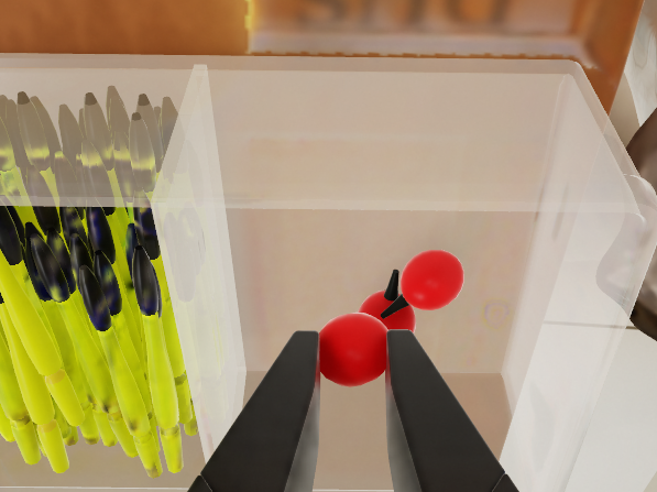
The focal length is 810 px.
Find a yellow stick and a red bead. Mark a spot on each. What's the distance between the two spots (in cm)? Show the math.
Yellow stick: at (172, 434), depth: about 15.2 cm
Red bead: at (351, 365), depth: about 12.7 cm
Offset in the image plane: about 3.8 cm
Depth offset = 15.2 - 12.7 = 2.5 cm
Distance = sqrt(offset in the image plane^2 + depth offset^2) = sqrt(3.8^2 + 2.5^2) = 4.5 cm
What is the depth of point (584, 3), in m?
0.12
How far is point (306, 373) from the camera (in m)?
0.12
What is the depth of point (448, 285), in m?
0.15
